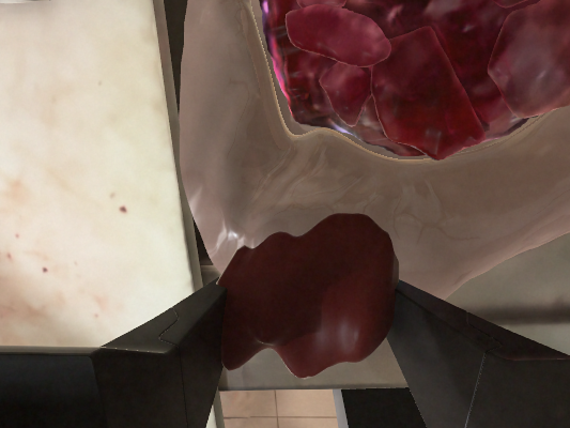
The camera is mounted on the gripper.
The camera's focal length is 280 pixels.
Relative to the camera, pixel (455, 395) sits at a depth of 2.6 inches.
From where the picture was taken, pixel (312, 248) is about 3.5 inches away.
Depth comparison of pixel (348, 309) and pixel (15, 248): the farther is pixel (15, 248).
From the lens, pixel (191, 285) is about 7.7 inches away.
Relative to the camera, pixel (138, 189) sits at a depth of 7.3 inches.
